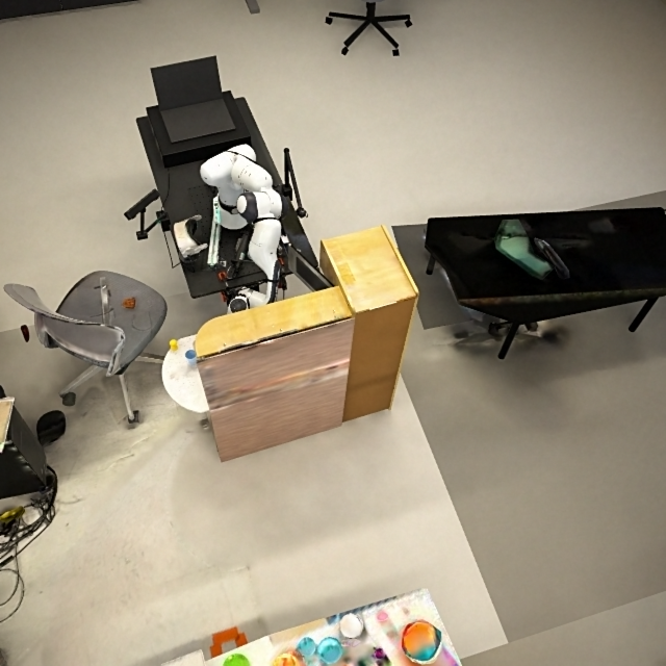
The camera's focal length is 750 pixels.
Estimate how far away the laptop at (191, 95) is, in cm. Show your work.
True size ≈ 37.6 cm
Edge pixels: (184, 61), (201, 137)
Size in the image = √((201 − 184)² + (137 − 61)²) = 78 px
Distance = focal length × true size / size in the image = 750 × 37.6 / 78 = 361.5 cm
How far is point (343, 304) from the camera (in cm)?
295.8
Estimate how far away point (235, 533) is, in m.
3.433
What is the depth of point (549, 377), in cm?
396.0
